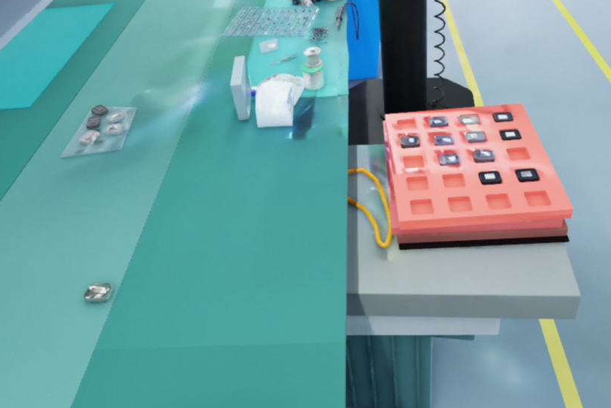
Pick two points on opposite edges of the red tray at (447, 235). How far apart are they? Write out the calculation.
Real size ≈ 36.9 cm
Opposite edges: (398, 243), (567, 227)
Apparent size = √((567 − 398)² + (243 − 227)²) = 170 px
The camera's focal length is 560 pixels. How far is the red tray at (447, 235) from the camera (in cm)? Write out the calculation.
Depth = focal length × real size ÷ apparent size = 560 × 36.9 ÷ 170 = 121.6 cm
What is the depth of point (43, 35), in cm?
213.1
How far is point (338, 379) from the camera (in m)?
0.906
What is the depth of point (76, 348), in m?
1.006
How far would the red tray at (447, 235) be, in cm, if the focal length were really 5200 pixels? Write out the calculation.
Depth = focal length × real size ÷ apparent size = 5200 × 36.9 ÷ 170 = 1128.7 cm
